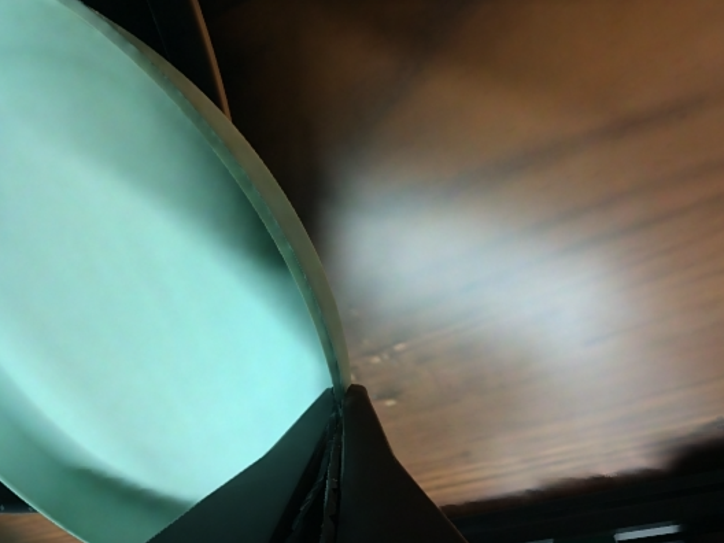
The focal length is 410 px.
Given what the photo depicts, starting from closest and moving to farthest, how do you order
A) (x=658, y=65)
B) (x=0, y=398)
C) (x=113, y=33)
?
1. (x=113, y=33)
2. (x=658, y=65)
3. (x=0, y=398)

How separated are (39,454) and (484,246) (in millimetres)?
193

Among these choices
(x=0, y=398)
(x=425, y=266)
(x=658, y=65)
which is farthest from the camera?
(x=0, y=398)

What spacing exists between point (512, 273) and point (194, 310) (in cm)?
9.6

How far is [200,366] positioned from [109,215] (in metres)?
0.048

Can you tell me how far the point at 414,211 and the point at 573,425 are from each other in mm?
109

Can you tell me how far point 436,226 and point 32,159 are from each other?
4.47 inches

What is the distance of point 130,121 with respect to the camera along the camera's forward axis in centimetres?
9.5

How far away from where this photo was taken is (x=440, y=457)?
0.178 metres

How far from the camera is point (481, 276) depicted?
5.20 inches

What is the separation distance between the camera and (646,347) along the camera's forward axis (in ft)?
0.444

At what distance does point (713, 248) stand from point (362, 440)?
12.2 cm

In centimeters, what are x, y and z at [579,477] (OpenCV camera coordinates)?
(9.4, 8.9, 17.2)

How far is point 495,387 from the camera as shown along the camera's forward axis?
0.506 feet

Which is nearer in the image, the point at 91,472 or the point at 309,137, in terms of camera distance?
the point at 309,137

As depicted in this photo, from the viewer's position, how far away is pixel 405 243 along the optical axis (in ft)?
0.429

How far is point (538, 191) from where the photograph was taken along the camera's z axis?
116mm

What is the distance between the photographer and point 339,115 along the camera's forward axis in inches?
4.52

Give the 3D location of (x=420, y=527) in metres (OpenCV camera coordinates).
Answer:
(0.006, 0.026, 0.041)

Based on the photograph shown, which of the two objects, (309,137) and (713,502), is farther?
(713,502)

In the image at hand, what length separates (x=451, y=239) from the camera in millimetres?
127

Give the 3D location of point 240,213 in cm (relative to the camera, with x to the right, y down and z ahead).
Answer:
(-2.8, -1.3, 9.4)

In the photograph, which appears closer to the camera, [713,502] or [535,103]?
[535,103]
